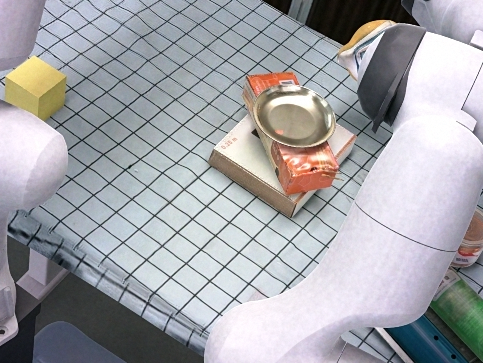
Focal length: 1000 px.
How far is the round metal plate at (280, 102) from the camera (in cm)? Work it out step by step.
Real size: about 13.8 cm
Opposite edges: (253, 102), (334, 129)
Apparent size = sqrt((334 - 253)^2 + (129 - 102)^2) = 85 px
Depth = focal length * real size / apparent size = 1000 * 13.8 / 85 = 162.4 cm
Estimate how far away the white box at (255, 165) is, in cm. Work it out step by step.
Real size: about 17.4 cm
Opposite edges: (225, 135), (299, 209)
Apparent size = sqrt((299 - 225)^2 + (209 - 135)^2) = 105 px
Depth = focal length * real size / apparent size = 1000 * 17.4 / 105 = 165.7 cm
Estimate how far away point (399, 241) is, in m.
0.93
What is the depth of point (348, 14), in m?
2.06
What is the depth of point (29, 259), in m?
2.25
